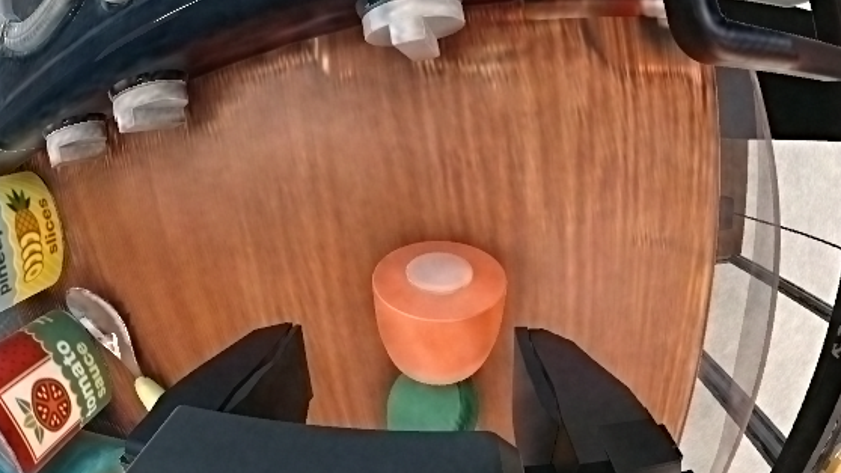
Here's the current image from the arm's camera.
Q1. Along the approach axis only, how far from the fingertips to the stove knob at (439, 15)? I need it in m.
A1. About 0.02 m.

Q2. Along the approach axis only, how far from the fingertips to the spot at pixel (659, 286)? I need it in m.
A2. About 0.04 m.

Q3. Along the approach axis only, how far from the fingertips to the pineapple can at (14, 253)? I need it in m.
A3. About 0.02 m.

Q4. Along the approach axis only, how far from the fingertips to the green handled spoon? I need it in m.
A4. About 0.04 m.

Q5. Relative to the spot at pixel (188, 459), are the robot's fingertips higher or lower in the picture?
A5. Higher.

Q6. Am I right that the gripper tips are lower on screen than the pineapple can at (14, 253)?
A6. Yes.

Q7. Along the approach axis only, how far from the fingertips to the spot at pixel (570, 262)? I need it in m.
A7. About 0.04 m.

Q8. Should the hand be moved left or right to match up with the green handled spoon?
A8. Left.

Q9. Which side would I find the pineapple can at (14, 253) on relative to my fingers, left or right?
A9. Left.

